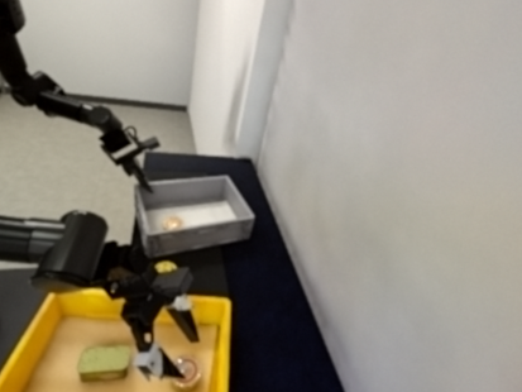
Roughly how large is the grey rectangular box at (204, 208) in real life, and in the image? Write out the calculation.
Physical size ~ 41.2 cm
Endpoints: (137, 221), (243, 201)
Size in the image = sqrt((243 - 137)**2 + (221 - 201)**2) = 108 px
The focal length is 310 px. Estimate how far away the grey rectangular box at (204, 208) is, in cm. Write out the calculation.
Distance = focal length * physical size / size in the image = 310 * 41.2 / 108 = 118.3 cm
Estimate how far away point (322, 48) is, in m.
1.108
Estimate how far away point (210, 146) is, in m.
2.556
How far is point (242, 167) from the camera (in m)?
1.714
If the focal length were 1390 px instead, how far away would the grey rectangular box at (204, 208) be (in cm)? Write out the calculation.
Distance = focal length * physical size / size in the image = 1390 * 41.2 / 108 = 530.3 cm
